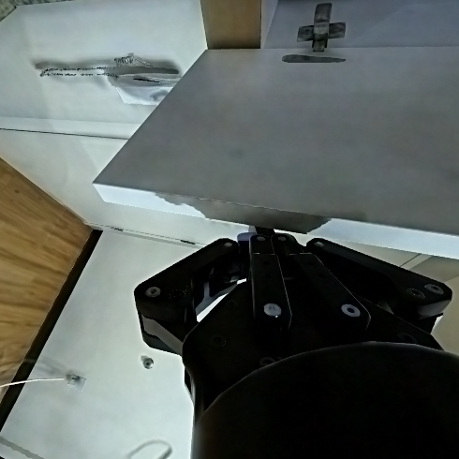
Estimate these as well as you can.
1. For the TCP to reach the spot at pixel (388, 61), what translation is needed in the TCP frame in centimeters? Use signs: + is right and down and forward.
[13.6, -11.4, 12.0]
